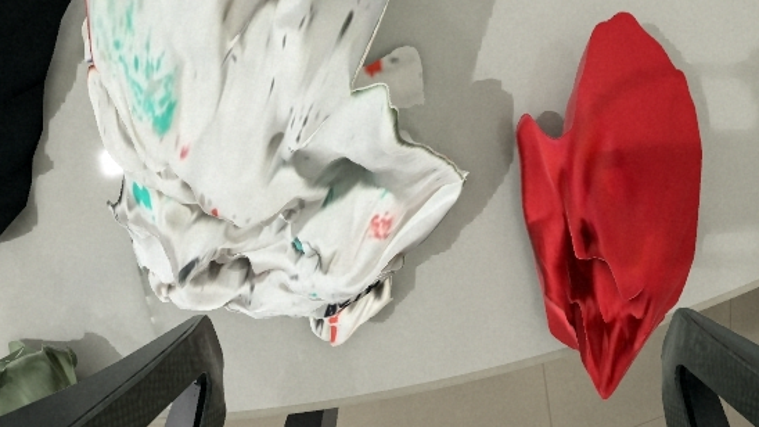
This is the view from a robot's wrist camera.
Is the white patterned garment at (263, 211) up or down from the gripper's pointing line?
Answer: Down
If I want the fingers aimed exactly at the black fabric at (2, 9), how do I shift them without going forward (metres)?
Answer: 0.288 metres to the left, 0.064 metres up
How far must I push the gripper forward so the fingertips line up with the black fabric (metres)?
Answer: 0.195 metres
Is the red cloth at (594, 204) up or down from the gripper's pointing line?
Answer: Down
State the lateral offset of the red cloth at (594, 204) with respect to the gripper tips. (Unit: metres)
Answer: 0.102 metres to the right
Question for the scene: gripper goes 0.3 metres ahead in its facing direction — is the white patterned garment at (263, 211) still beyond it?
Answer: No
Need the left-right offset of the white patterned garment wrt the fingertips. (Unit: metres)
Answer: 0.089 metres to the left
